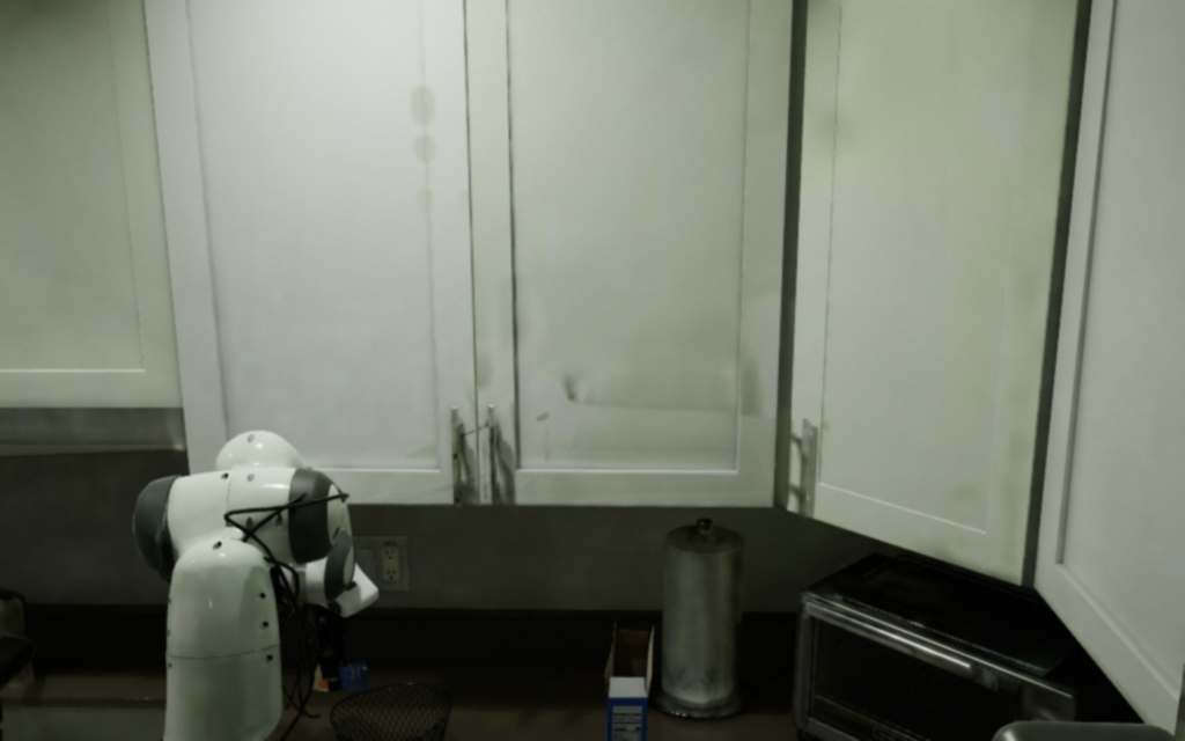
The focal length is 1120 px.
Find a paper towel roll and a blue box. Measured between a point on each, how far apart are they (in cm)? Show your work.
Paper towel roll: pixel (708, 625), depth: about 190.8 cm
Blue box: pixel (632, 646), depth: about 176.3 cm
Difference in the image plane: about 13.6 cm
Depth difference = 190.8 - 176.3 = 14.5 cm
Total distance = sqrt(difference in the image plane^2 + depth difference^2) = sqrt(13.6^2 + 14.5^2) = 19.9 cm
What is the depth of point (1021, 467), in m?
1.407
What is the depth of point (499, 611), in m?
2.118
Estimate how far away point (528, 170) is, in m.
1.603
